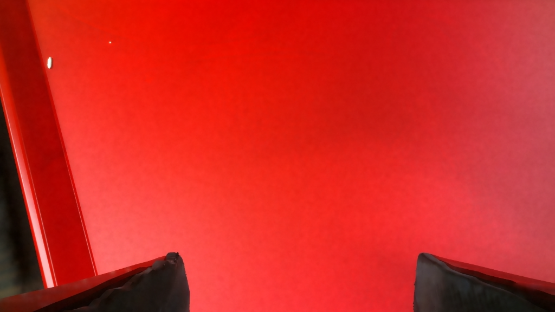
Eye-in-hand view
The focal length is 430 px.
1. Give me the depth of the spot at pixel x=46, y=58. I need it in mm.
207mm or so.
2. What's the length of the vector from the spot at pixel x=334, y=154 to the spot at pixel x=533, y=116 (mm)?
Best guess: 98mm.
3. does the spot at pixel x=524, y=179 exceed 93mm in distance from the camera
yep
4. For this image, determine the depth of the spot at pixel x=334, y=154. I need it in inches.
7.9in.
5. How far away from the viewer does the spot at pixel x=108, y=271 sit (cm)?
18.7cm, roughly.
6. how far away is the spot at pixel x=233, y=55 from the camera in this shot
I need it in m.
It's about 0.210m away.
